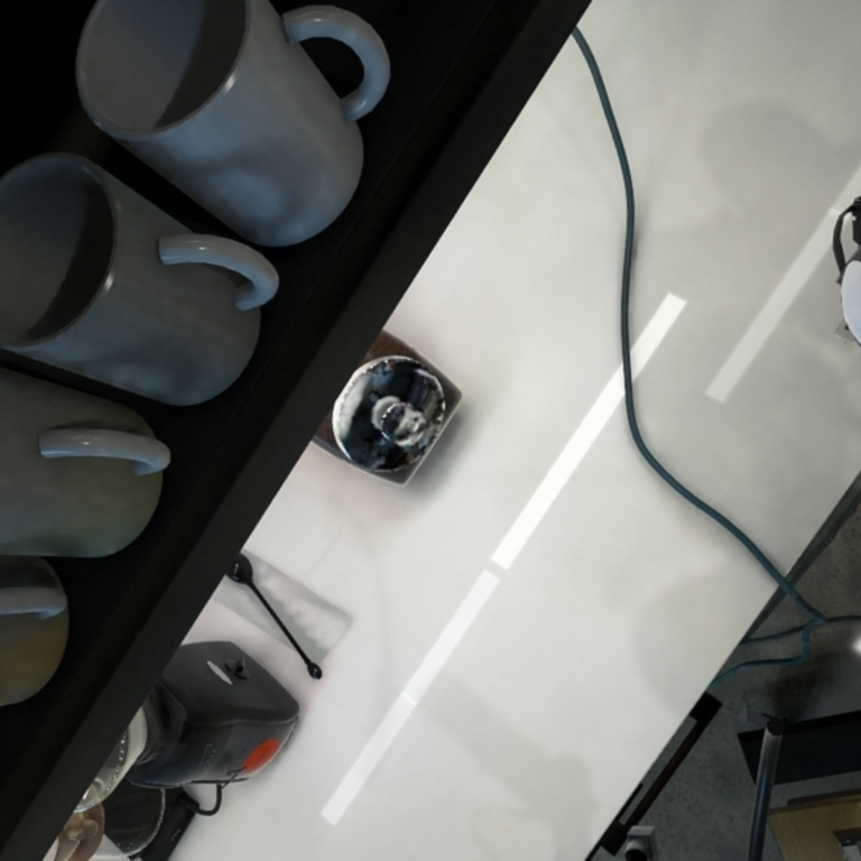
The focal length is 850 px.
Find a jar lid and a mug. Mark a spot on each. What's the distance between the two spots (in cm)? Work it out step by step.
Jar lid: pixel (364, 424), depth: about 89.7 cm
Mug: pixel (270, 167), depth: about 34.9 cm
Offset across the image: about 12.2 cm
Depth offset = 89.7 - 34.9 = 54.8 cm
Total distance = sqrt(offset across the image^2 + depth offset^2) = sqrt(12.2^2 + 54.8^2) = 56.1 cm
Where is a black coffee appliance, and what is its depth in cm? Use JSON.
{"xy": [232, 728], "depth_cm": 94.1}
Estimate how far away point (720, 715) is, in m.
1.641
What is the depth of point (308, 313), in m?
0.406
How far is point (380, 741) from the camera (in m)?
1.023
